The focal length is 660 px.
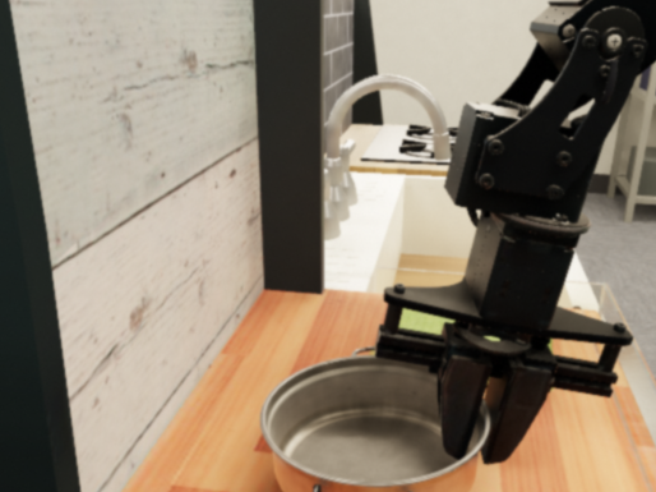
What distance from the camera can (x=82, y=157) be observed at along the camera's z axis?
0.831ft

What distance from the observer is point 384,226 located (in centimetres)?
68.6

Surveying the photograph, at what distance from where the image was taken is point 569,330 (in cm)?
26.1

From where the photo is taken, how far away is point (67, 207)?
9.65 inches

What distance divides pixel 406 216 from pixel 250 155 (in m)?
0.471

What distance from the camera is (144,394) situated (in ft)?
1.044

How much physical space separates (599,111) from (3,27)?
17.7 centimetres

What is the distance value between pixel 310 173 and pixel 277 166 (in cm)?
2.5

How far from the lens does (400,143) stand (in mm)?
1028

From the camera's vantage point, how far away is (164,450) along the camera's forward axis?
0.328m

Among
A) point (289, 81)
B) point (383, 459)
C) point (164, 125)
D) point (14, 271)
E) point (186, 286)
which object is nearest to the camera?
point (14, 271)

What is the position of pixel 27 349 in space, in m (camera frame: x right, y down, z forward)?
(-0.070, 0.024, 0.154)

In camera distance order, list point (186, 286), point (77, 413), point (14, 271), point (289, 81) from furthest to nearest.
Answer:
point (289, 81) → point (186, 286) → point (77, 413) → point (14, 271)

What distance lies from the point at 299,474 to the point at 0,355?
0.449 ft

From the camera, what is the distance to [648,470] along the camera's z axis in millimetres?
314

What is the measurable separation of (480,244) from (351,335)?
183mm

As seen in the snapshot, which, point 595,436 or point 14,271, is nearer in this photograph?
point 14,271

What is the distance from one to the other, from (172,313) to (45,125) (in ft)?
0.458

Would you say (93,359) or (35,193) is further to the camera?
(93,359)

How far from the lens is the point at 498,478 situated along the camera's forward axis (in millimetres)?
308

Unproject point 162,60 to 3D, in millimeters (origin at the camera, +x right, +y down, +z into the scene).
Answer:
(-78, -87, 316)

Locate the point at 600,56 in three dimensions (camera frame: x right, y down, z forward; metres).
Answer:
(0.088, -0.061, 0.214)

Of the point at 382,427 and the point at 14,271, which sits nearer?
the point at 14,271
